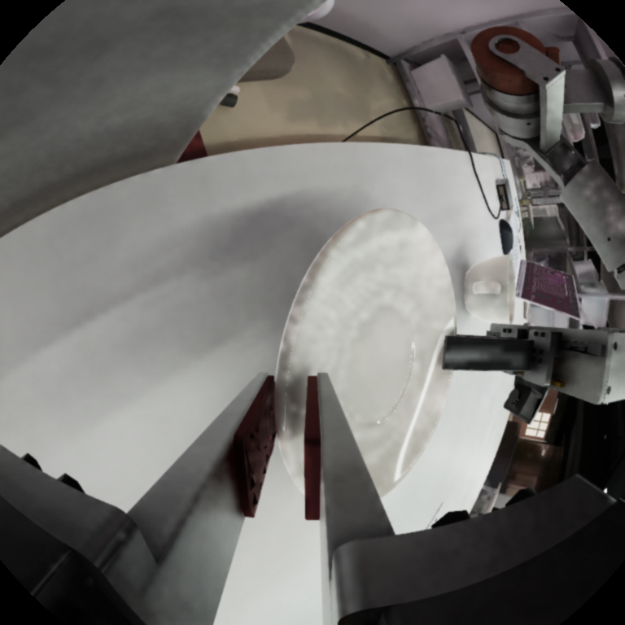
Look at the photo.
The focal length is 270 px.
Q1. how far is it the surface at (484, 246) to the white cup seen at (494, 286)
In millimetres, please.
A1. 222 millimetres

Q2. What distance separates the surface at (290, 177) from the camera? In millimetres, please.
A2. 135 millimetres

Q3. Can you tell how far the white cup seen at (494, 286) is from the camera? In millimetres, please.
A3. 263 millimetres

Q4. What's the additional depth of the surface at (276, 604) compared with the surface at (123, 216)? In millimetres, please.
A4. 53 millimetres

Q5. Which is further off, the surface at (297, 377) or the surface at (439, 465)?
A5. The surface at (439, 465)

